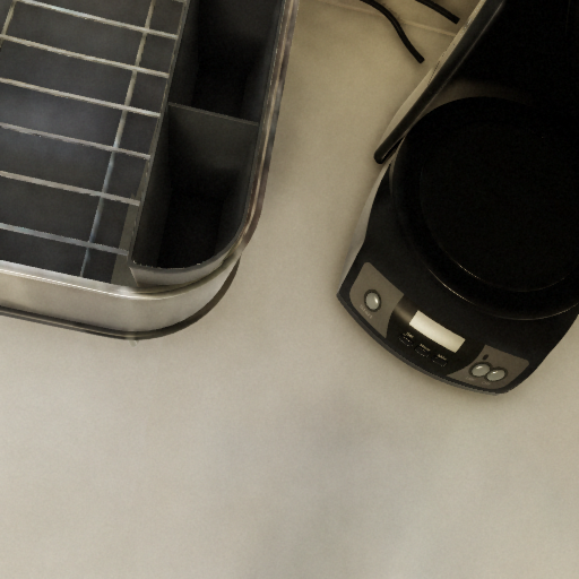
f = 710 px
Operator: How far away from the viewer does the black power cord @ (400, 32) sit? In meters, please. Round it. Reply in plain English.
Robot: The black power cord @ (400, 32) has a depth from the camera of 0.59 m.
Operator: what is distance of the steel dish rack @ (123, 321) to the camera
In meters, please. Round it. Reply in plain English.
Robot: The photo places the steel dish rack @ (123, 321) at a depth of 0.39 m.
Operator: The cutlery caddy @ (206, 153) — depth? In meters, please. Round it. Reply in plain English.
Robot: The estimated depth of the cutlery caddy @ (206, 153) from the camera is 0.40 m.
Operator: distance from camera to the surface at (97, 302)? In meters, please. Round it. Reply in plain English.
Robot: The z-distance from the camera to the surface at (97, 302) is 0.36 m.
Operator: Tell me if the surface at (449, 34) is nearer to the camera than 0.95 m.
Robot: Yes
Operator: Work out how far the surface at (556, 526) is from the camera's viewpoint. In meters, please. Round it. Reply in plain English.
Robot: Relative to the camera, the surface at (556, 526) sits at a depth of 0.49 m.
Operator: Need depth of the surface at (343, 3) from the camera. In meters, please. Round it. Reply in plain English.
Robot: The photo places the surface at (343, 3) at a depth of 0.59 m.
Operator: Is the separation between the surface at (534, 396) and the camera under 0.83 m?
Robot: Yes
